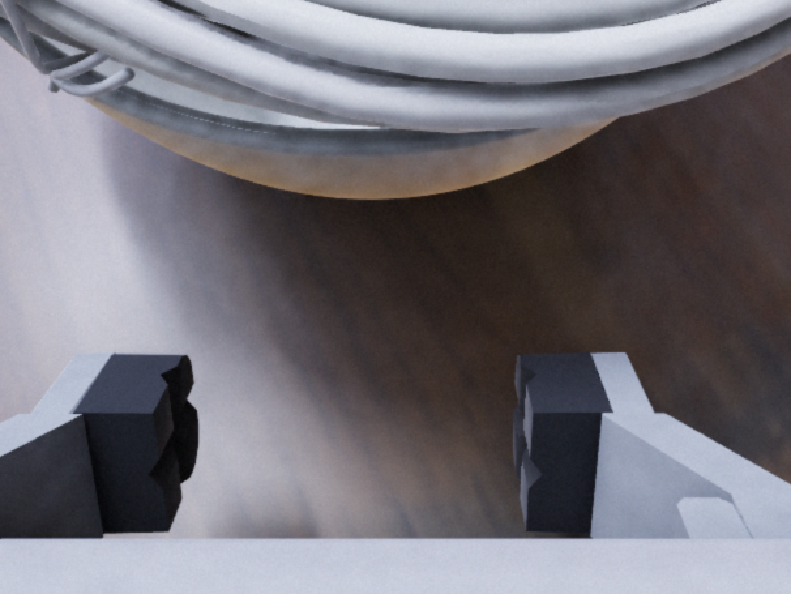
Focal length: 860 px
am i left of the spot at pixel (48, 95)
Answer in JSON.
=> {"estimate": false}
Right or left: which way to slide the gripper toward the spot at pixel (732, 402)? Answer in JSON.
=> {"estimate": "right"}
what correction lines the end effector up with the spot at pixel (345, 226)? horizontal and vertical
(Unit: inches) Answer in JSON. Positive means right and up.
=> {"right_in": -0.2, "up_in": 0.1}
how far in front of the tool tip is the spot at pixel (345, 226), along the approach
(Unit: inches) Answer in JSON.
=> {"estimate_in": 2.3}
